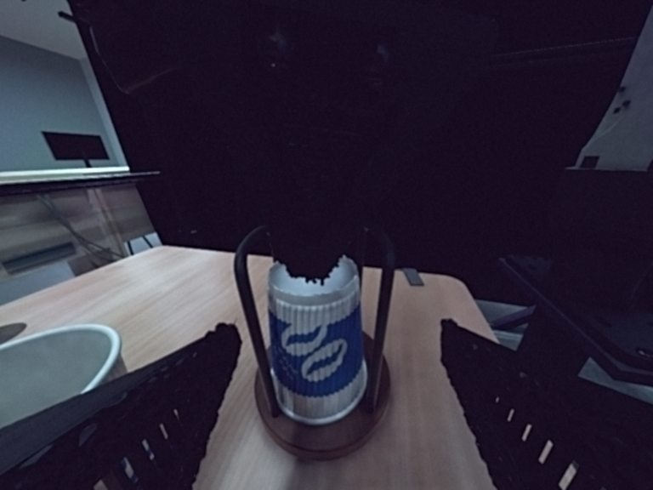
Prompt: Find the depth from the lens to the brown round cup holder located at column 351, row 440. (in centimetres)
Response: 12.3 centimetres.

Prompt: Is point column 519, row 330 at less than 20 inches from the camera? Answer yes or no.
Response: No.

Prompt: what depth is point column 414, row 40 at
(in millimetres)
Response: 39 millimetres.

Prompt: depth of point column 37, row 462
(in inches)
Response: 1.3 inches.

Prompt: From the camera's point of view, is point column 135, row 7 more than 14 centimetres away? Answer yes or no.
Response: No.

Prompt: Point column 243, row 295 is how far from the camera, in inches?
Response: 3.8 inches.

